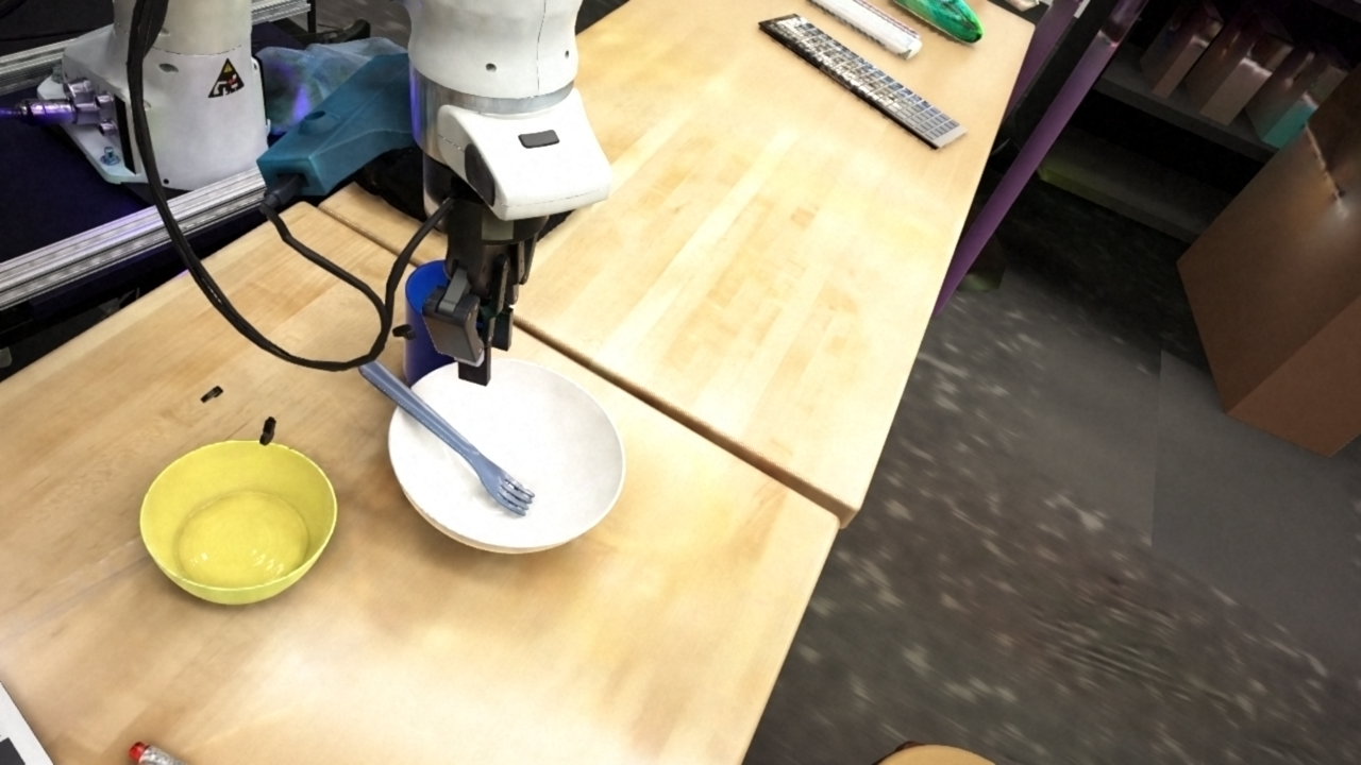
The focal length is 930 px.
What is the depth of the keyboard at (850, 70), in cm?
154.6
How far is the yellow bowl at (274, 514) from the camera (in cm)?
62.5
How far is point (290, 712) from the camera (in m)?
0.587
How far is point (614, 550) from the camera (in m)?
0.746
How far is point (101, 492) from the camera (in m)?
0.642
